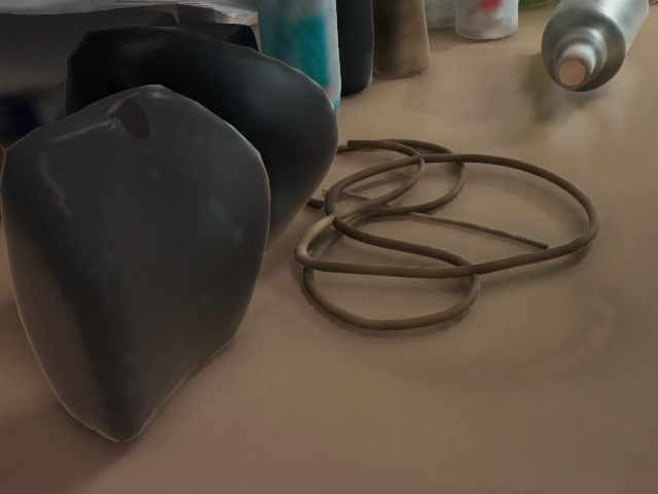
Prompt: Depth estimate for pixel x=584, y=61, please. Roughly is fine.
Response: I'd estimate 35 cm.

Prompt: is the camera less than 23 cm away from pixel x=380, y=21
True or false?
Response: False

Prompt: If I'm looking through this camera, how far away is pixel x=363, y=14? Roughly is fine.
Response: Depth: 40 cm.

Prompt: What's the depth to the silver canister at x=575, y=46? Roughly is fine.
Response: The camera is 36 cm from the silver canister at x=575, y=46.

Prompt: Less than 18 cm between the lens and pixel x=584, y=77? True or false?
Response: False

Prompt: In this picture, how far from the camera is pixel x=67, y=46? Roughly is fine.
Response: It's about 42 cm away.

Prompt: what depth is pixel x=62, y=304 at
Roughly is fine.
Response: 17 cm.

Prompt: how far is pixel x=584, y=77 from the silver canister at x=575, y=46 in real life
Roughly is fine.
Response: Around 2 cm.

